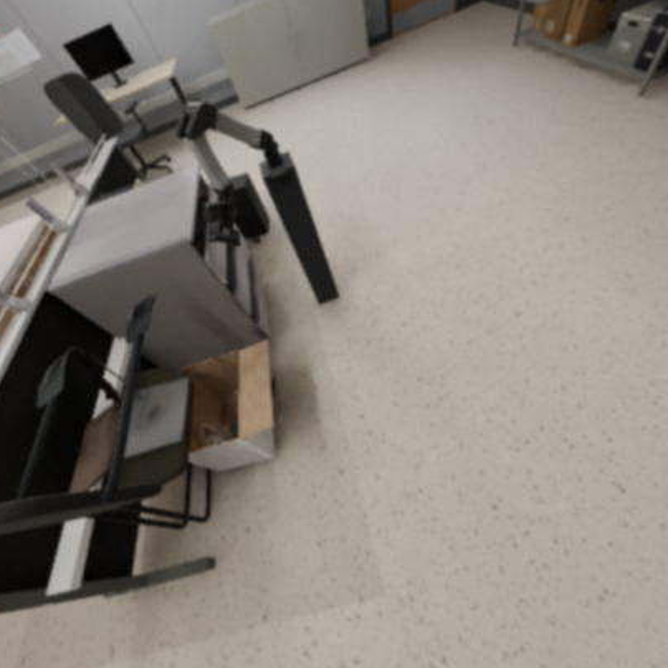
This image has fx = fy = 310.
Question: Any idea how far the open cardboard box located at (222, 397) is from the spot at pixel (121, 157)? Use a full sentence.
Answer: The open cardboard box located at (222, 397) and the spot at pixel (121, 157) sit about 1.78 m from each other.

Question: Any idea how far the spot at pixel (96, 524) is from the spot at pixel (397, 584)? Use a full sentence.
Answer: The spot at pixel (96, 524) and the spot at pixel (397, 584) sit about 1.13 m from each other.

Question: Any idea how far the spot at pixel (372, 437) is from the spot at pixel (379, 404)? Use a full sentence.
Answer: The spot at pixel (372, 437) and the spot at pixel (379, 404) sit about 0.16 m from each other.

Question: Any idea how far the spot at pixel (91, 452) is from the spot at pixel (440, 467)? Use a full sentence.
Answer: The spot at pixel (91, 452) and the spot at pixel (440, 467) sit about 1.36 m from each other.

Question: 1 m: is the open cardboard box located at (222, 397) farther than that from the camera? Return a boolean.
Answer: true

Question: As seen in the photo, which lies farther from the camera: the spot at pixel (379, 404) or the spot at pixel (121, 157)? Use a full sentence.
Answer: When the spot at pixel (379, 404) and the spot at pixel (121, 157) are compared by camera distance, the farther is the spot at pixel (121, 157).

